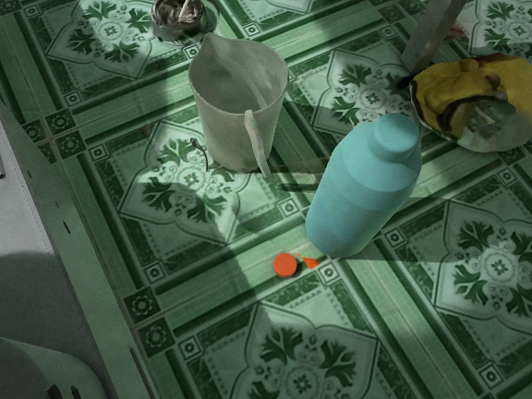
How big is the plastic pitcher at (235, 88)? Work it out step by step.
Real size ≈ 17.0 cm
Edges: (221, 165), (245, 39)
Size in pixels = √((245 − 221)² + (165 − 39)²) = 128 px
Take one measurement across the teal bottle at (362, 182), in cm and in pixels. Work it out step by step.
Real size ≈ 8.8 cm
Edges: (331, 154), (396, 212)
Size in pixels = √((396 − 331)² + (212 − 154)²) = 87 px
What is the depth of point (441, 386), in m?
0.536
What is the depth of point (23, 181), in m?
0.358
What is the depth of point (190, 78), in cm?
52.0
